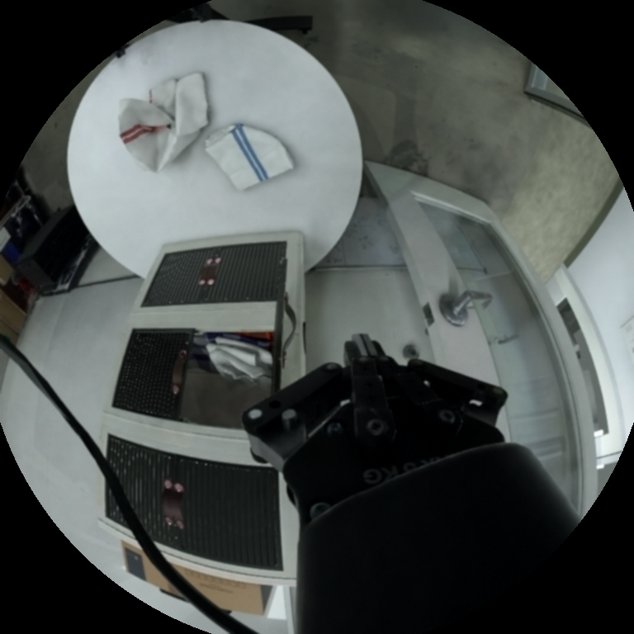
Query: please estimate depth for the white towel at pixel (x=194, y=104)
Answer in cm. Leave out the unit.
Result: 27
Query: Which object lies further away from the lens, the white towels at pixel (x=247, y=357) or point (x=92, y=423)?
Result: point (x=92, y=423)
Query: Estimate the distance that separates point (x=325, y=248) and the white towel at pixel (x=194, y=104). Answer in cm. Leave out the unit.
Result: 54
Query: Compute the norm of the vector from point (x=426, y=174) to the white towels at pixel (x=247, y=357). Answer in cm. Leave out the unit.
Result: 138
